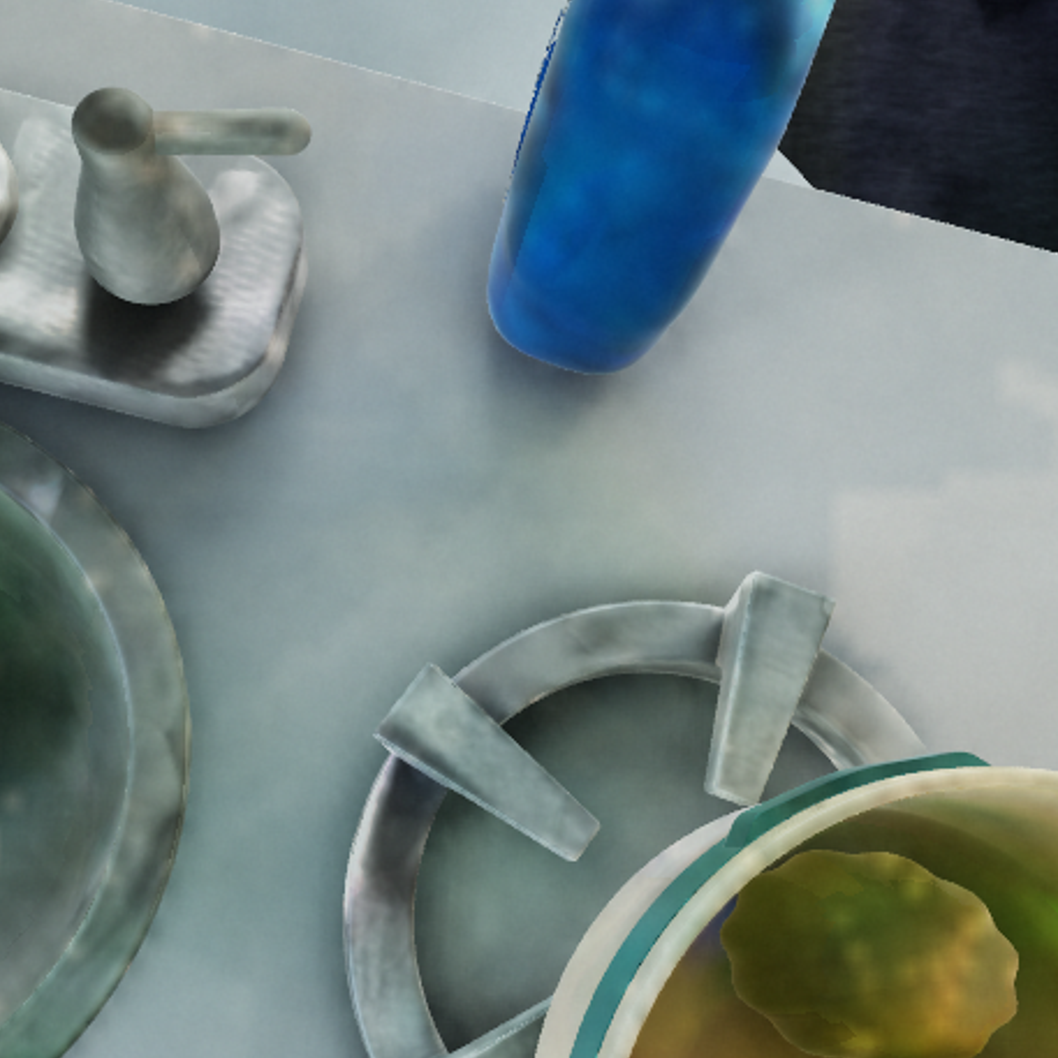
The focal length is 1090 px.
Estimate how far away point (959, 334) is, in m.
0.263
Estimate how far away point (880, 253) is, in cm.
26.5
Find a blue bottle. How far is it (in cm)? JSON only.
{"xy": [700, 75], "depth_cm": 16.3}
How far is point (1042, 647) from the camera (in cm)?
24.8
